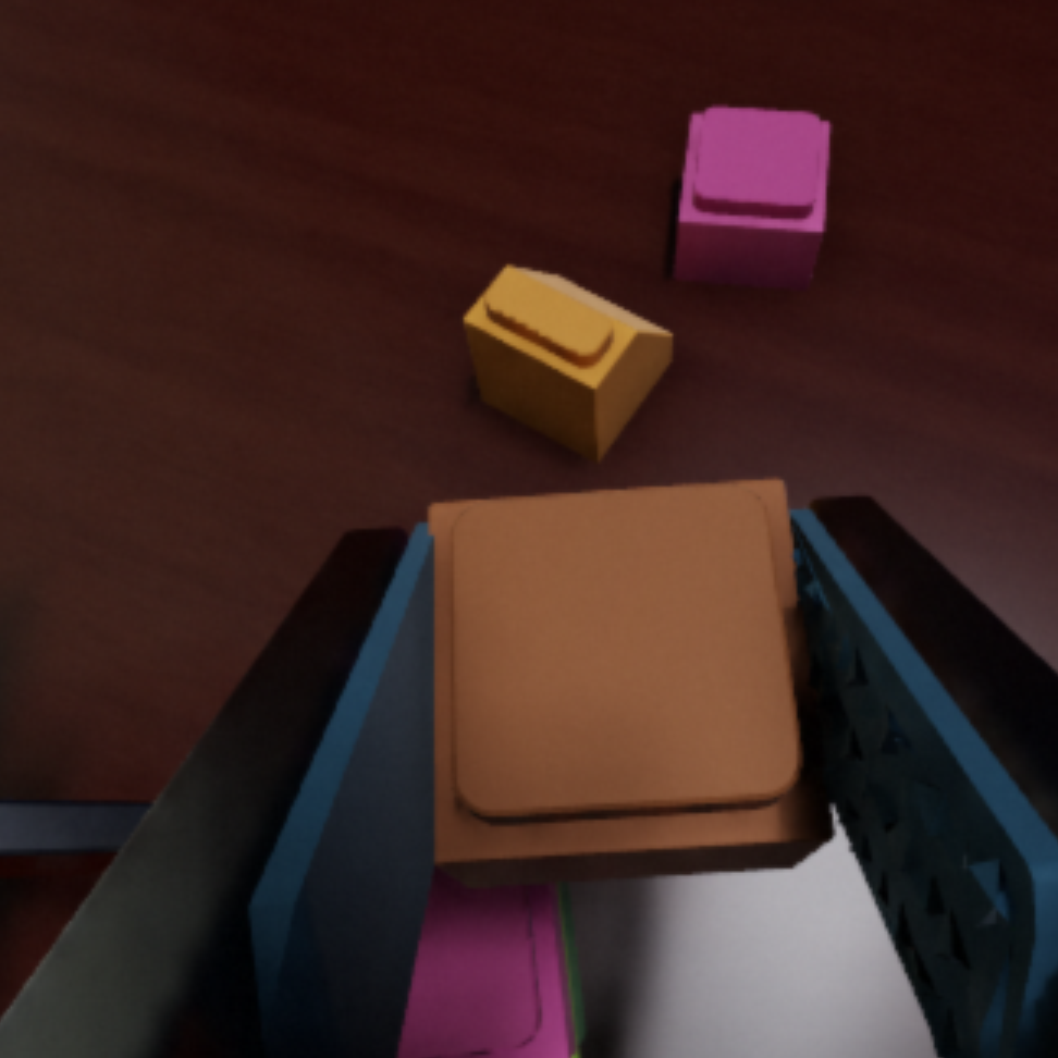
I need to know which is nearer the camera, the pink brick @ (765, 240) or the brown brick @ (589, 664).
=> The pink brick @ (765, 240) and the brown brick @ (589, 664) differ in depth, and the closer of them is the brown brick.
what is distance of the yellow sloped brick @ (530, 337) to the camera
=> The distance between the lens and the yellow sloped brick @ (530, 337) is 19.3 centimeters.
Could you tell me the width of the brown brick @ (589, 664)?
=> A grasp on the brown brick @ (589, 664) requires a jaw opening of about 3.1 centimeters.
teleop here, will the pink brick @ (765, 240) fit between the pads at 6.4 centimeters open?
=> yes
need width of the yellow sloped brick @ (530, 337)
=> Width-wise, the yellow sloped brick @ (530, 337) comes in at 4.3 centimeters.
